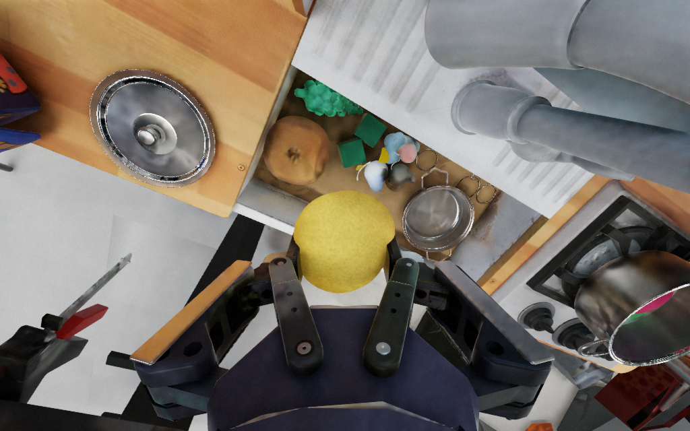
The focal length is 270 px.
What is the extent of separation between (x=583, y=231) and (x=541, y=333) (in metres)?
0.175

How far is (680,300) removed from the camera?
31.2 centimetres

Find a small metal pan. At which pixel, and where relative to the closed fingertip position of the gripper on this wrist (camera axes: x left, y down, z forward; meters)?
(431, 213), offset (-0.130, -0.020, 0.214)

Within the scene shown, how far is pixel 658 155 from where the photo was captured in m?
0.105

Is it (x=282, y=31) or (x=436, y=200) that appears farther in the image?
(x=436, y=200)

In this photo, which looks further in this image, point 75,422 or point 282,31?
point 75,422

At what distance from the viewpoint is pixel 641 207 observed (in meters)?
0.283

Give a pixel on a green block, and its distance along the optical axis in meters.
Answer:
[370, 131], 0.325 meters

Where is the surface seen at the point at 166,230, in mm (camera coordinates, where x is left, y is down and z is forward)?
(617, 52, 928)

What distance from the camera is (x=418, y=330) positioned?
3.841 feet

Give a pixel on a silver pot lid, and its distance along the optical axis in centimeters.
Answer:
[150,151], 24.2 centimeters

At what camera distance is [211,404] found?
3.19 inches

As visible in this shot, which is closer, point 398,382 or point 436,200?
point 398,382

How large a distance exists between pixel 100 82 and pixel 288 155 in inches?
6.30

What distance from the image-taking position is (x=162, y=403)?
91mm

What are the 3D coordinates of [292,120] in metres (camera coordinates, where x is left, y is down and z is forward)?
(0.056, -0.102, 0.290)

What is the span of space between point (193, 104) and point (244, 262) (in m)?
0.170

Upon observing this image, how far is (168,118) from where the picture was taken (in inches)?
9.08

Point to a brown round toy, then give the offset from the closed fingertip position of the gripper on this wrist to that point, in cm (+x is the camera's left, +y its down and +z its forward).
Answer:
(305, 143), offset (4.2, -9.4, 10.5)

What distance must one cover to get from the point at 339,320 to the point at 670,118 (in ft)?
0.639

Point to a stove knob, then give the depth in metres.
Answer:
(531, 319), 0.358 metres

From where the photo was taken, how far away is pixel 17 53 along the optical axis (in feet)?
0.678
